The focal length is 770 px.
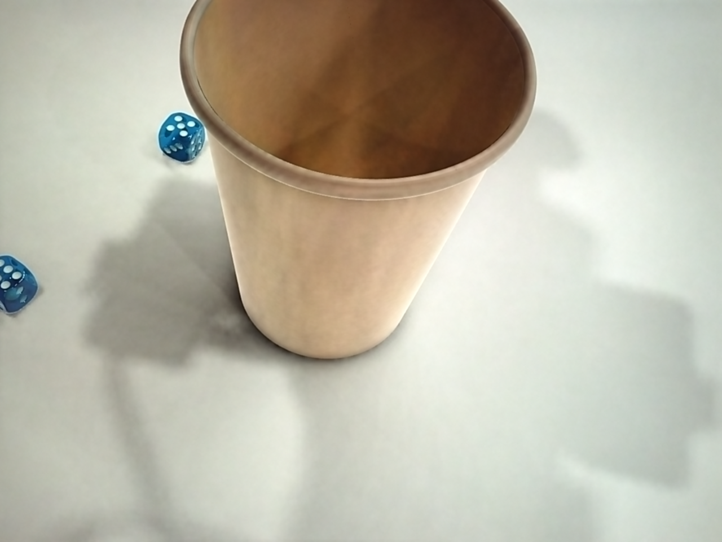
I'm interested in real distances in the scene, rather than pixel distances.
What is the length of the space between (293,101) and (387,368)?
0.268 ft

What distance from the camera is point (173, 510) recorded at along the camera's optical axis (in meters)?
0.199

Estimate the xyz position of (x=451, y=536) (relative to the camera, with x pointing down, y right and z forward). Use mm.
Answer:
(70, 24, 204)

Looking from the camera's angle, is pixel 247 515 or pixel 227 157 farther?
pixel 247 515

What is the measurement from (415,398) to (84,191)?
125mm

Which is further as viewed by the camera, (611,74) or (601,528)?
(611,74)

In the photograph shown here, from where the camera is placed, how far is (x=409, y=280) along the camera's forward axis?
19.6 centimetres

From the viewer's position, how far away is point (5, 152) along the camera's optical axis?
0.254m

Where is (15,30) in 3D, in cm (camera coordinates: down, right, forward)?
(-8.9, -12.7, 28.5)

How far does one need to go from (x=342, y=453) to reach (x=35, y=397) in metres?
0.085

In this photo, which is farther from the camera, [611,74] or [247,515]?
[611,74]

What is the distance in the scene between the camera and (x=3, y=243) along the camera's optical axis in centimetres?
23.6

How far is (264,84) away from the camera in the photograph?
20.3 centimetres

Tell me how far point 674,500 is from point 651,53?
193 mm

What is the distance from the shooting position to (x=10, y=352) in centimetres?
21.7

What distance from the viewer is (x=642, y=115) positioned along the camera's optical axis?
0.304 meters

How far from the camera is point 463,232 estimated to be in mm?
260
